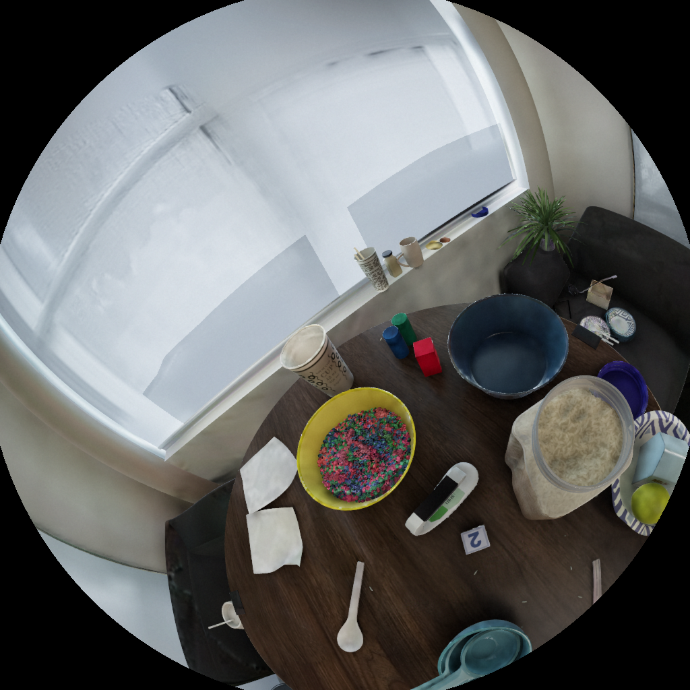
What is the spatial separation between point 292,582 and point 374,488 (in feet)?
0.721

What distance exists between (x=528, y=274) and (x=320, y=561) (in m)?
1.379

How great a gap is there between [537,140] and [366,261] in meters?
1.369

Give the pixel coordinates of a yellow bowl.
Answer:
(346,402)

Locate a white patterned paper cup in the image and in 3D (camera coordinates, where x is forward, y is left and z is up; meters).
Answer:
[333,378], at (0.413, 0.019, -0.056)

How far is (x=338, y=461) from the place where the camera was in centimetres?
32.6

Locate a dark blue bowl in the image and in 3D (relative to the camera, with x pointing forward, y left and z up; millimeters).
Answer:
(493, 335), at (357, -245, 15)

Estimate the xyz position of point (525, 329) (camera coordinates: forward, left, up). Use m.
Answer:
(0.319, -0.285, 0.024)

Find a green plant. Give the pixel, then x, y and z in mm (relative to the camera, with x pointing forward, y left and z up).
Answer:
[548, 240], at (871, -1022, 524)

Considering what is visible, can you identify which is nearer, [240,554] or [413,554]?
[413,554]

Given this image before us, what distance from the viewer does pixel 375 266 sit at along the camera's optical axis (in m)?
0.862

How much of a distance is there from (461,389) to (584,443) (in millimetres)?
216

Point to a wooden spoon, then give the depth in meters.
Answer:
[350, 621], 0.173 meters

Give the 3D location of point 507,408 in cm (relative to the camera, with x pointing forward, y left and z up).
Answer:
(28.0, -22.2, -8.7)

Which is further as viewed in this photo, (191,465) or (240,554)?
(191,465)

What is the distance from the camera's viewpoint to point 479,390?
320mm

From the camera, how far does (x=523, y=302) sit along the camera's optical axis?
0.304 metres

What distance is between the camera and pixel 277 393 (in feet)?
3.405

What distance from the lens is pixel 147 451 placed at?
92.6 centimetres

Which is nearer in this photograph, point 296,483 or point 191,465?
point 296,483

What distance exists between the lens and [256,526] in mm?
342

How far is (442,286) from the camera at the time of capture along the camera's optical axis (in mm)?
1060
